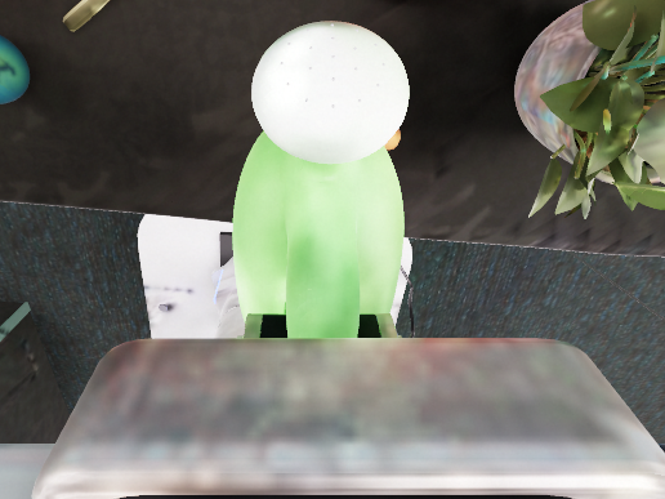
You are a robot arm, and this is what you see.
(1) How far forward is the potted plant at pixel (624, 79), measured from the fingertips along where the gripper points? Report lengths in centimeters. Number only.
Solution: 13.8
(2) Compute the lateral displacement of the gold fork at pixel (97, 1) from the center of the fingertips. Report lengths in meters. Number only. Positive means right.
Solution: -0.188
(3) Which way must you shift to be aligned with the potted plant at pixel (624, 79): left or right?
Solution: right
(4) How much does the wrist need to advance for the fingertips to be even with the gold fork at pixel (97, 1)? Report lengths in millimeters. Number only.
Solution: 310
